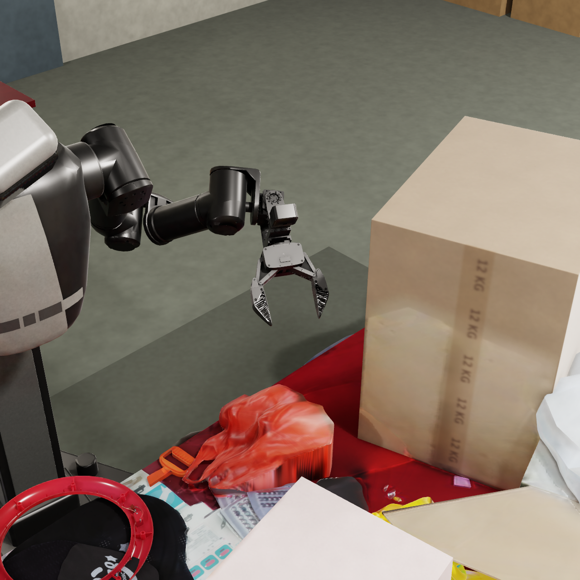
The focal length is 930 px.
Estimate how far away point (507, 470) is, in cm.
174.8
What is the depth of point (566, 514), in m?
1.518
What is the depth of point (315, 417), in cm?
178.5
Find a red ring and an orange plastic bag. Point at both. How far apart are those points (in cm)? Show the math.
Red ring: pixel (95, 485), depth ≈ 178.2 cm
Orange plastic bag: pixel (246, 459), depth ≈ 177.5 cm
Difference in the image plane ≈ 29.3 cm
Depth difference = 178.2 − 177.5 = 0.7 cm
Straight-line distance = √(difference in the image plane² + depth difference²) = √(29.3² + 0.7²) = 29.3 cm
